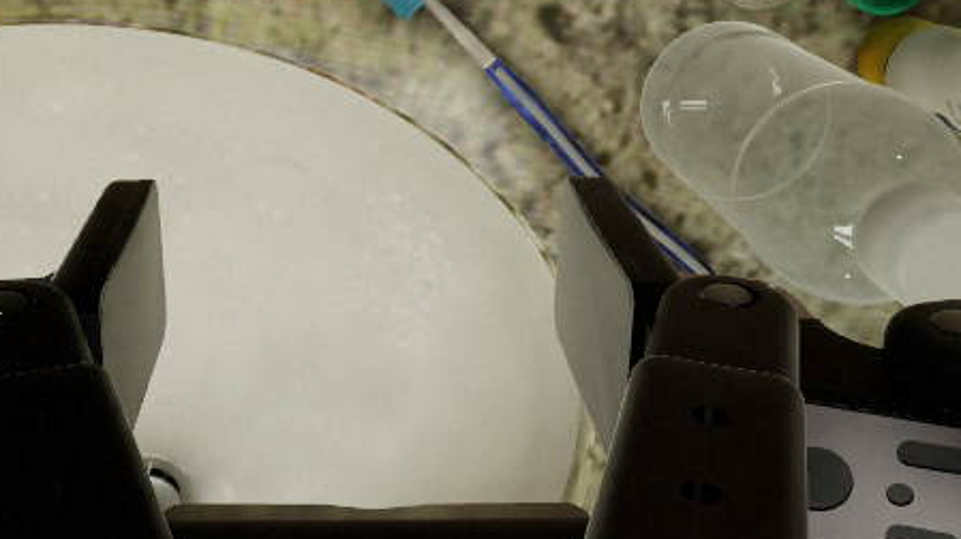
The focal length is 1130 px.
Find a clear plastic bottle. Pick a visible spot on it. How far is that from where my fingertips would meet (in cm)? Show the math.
Where the fingertips would meet: at (359, 240), depth: about 15.3 cm
Clear plastic bottle: at (807, 140), depth: about 29.4 cm
Forward = object depth - fingertip depth = 29.4 - 15.3 = 14.1 cm
Right of the fingertips: about 11.9 cm
Down from the fingertips: about -0.9 cm
Distance = sqrt(forward^2 + right^2 + down^2) = sqrt(14.1^2 + 11.9^2 + (-0.9)^2) = 18.5 cm
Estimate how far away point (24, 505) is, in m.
0.066
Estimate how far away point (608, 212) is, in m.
0.131
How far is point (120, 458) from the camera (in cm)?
7.0
